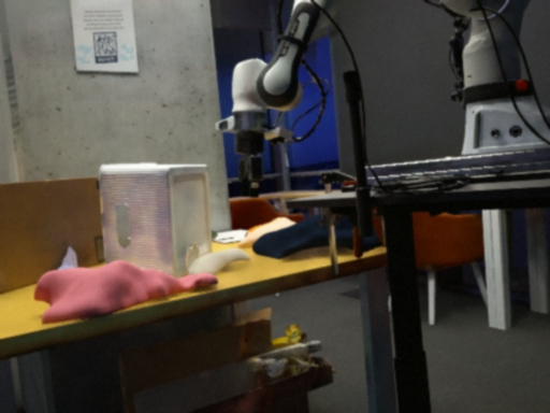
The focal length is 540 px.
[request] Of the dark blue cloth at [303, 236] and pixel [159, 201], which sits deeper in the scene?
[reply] dark blue cloth at [303, 236]
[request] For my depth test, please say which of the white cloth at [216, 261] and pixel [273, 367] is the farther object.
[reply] pixel [273, 367]
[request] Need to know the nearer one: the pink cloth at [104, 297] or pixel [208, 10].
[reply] pink cloth at [104, 297]
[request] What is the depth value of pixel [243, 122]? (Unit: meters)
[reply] 1.36
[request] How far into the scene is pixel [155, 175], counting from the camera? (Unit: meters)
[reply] 1.25
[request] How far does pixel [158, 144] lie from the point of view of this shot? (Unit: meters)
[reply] 2.02
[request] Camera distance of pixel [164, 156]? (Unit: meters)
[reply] 2.04
